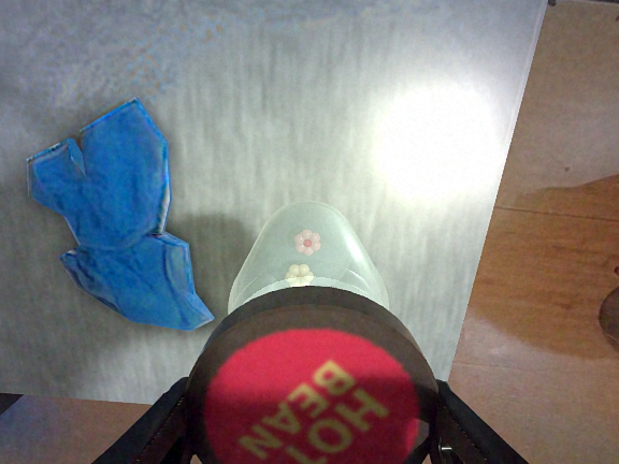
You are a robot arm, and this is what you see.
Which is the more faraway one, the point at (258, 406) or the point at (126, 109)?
The point at (126, 109).
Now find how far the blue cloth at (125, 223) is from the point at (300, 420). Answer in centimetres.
18.6 centimeters.
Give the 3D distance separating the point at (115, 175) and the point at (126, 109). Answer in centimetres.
4.3 centimeters.
